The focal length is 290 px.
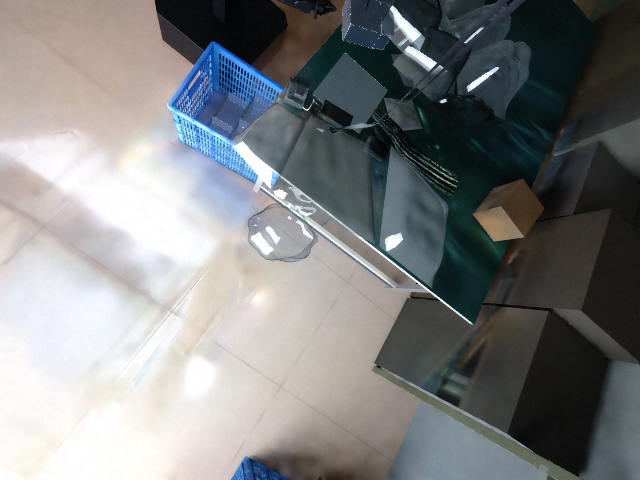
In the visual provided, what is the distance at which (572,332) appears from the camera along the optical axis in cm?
131.4

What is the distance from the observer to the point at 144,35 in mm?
1853

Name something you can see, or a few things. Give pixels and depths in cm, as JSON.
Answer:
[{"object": "grey plastic sheet", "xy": [272, 145], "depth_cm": 119.6}, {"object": "blue plastic crate", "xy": [212, 51], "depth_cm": 160.9}, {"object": "carton", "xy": [515, 216], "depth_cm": 144.1}]

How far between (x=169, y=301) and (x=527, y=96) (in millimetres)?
2524

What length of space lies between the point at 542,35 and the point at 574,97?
478 millimetres

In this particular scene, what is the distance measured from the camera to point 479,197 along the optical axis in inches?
63.37

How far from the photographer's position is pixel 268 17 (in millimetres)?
1884

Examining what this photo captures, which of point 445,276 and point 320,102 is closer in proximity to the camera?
point 320,102

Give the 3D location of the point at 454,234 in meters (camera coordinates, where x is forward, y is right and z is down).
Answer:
(1.520, 0.695, -0.028)

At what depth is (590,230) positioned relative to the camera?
1364 millimetres

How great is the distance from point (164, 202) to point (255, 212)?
539 mm

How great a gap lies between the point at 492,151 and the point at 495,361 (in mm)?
1133

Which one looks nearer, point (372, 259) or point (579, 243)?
point (579, 243)

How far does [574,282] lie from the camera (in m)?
1.278

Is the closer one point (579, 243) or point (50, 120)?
point (579, 243)

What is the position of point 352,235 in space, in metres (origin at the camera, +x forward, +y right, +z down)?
(2.153, 0.238, -0.033)

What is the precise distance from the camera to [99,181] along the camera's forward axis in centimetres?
167.2

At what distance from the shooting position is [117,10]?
181.9 cm
